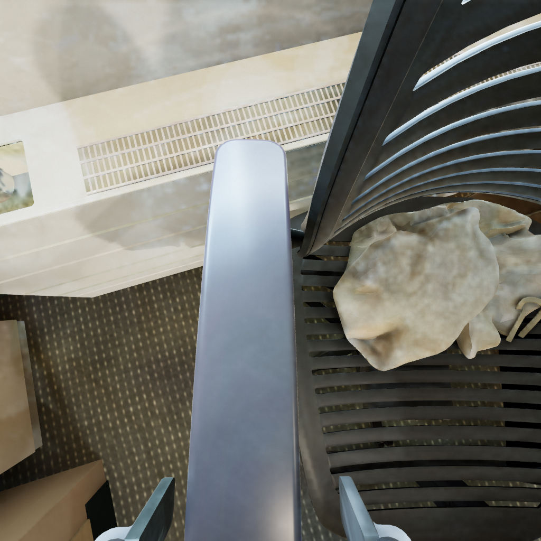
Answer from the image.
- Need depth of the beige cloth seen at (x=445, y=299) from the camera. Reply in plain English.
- It's roughly 0.318 meters from the lens.
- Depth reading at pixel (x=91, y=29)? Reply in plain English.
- I'd say 0.217 meters.
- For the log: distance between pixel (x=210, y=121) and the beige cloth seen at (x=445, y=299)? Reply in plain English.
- They're about 0.352 meters apart.
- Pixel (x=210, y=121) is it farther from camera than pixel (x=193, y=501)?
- Yes
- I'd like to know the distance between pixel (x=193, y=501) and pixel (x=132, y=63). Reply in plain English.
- 0.358 meters or so.
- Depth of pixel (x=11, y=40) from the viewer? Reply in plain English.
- Roughly 0.210 meters.
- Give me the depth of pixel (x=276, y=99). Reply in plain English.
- Pixel (x=276, y=99) sits about 0.275 meters away.
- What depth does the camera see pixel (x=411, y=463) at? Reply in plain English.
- Depth: 0.384 meters.
